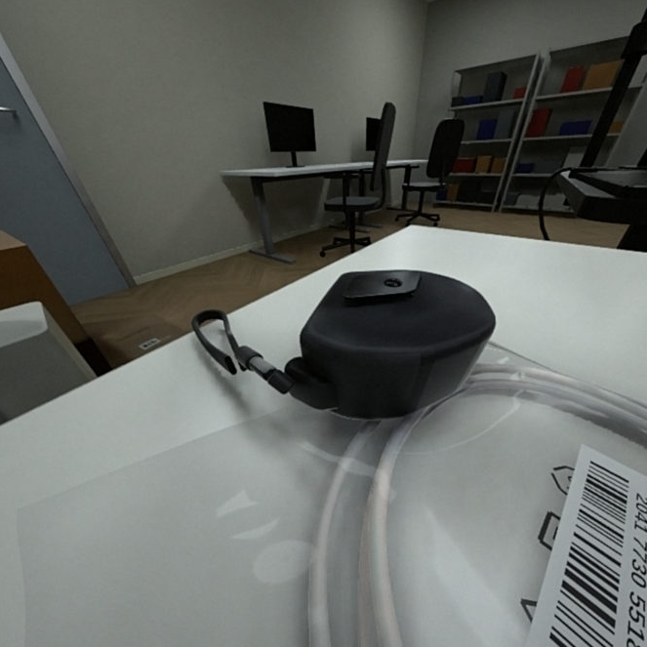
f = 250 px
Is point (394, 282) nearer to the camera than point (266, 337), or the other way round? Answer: point (394, 282)
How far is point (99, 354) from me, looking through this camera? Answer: 105.7 cm
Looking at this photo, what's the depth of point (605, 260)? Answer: 19.5 cm
